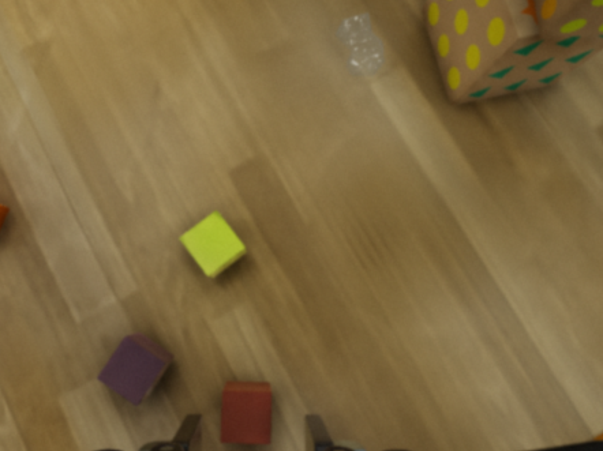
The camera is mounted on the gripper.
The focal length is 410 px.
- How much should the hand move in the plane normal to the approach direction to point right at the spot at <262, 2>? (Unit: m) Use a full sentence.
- In the gripper frame, pointing the fingers straight at the spot at <262, 2> calls for a shift of 0.005 meters to the right and 0.258 meters up.
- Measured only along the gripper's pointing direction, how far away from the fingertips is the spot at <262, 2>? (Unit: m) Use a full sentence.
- Along the tool axis, the spot at <262, 2> sits beyond the tool tip by 0.048 meters.
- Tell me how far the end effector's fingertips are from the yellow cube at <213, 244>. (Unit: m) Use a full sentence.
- Distance from the claw tips to the yellow cube at <213, 244> is estimated at 0.097 meters.
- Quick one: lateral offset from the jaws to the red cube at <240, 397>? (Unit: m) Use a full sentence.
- The TCP must translate sideways to align with the red cube at <240, 397>, by 0.007 meters to the left.
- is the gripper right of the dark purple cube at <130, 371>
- yes
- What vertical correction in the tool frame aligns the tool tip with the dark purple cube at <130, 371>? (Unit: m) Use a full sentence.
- In the wrist camera image, the vertical offset of the dark purple cube at <130, 371> from the gripper's pointing line is 0.026 meters up.
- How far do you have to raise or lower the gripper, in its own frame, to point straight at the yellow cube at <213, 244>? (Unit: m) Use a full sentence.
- For the arm to point straight at the yellow cube at <213, 244>, its up/down shift in the gripper's frame is 0.092 meters up.
